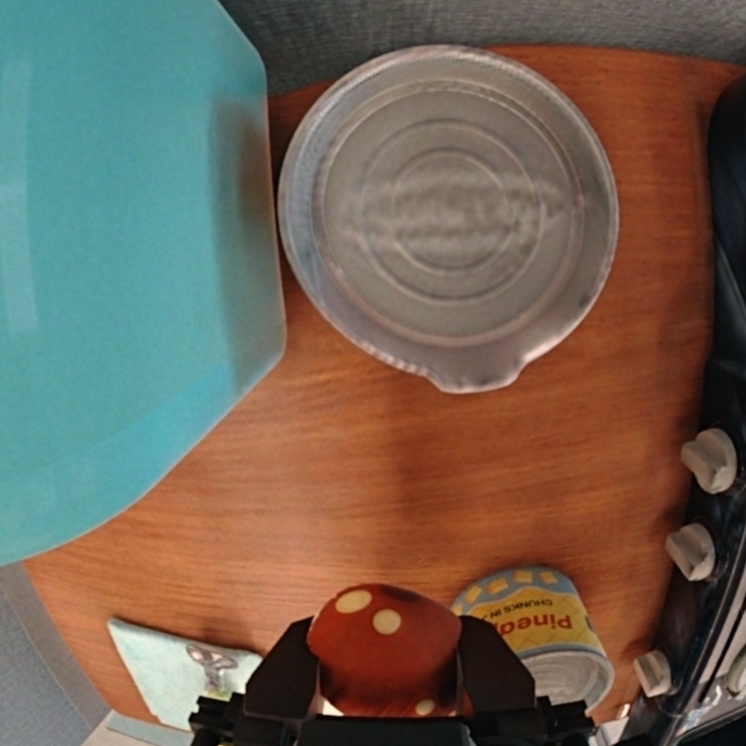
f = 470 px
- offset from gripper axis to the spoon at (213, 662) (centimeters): 10.2 left, then 9.4 down
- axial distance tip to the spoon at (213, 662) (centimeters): 6.6
